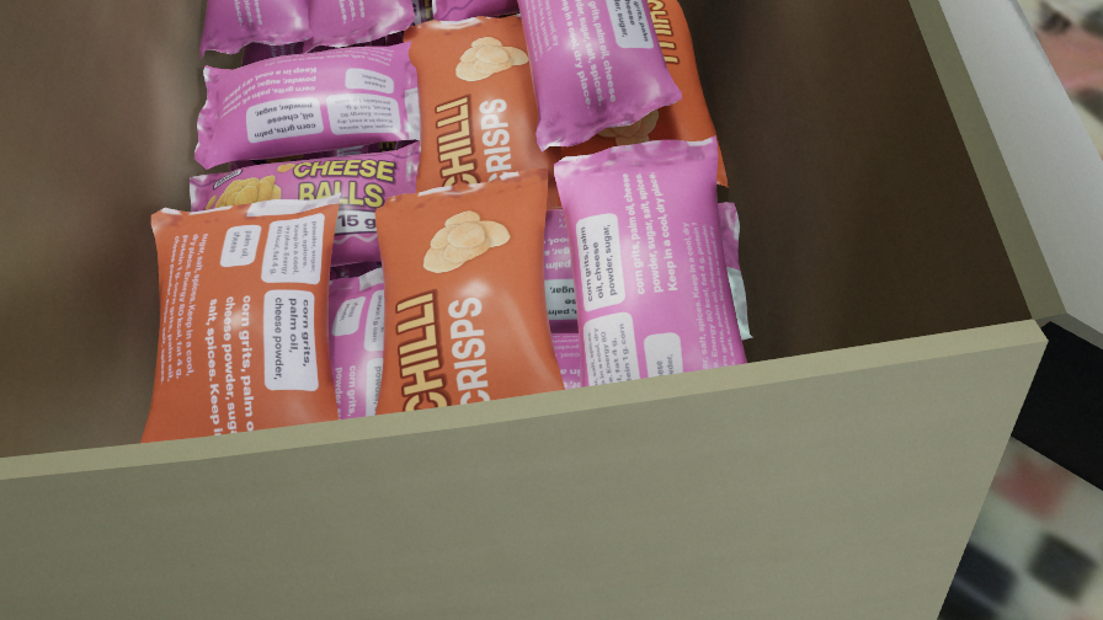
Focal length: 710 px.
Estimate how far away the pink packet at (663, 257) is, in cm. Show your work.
Physical size ≈ 6.4 cm
Edges: (572, 270), (723, 249)
Size in the image = √((723 − 572)² + (270 − 249)²) = 152 px
Depth = focal length × physical size ÷ size in the image = 710 × 6.4 ÷ 152 = 29.9 cm
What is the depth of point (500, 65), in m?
0.389
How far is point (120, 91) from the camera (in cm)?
36.3
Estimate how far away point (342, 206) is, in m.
0.364
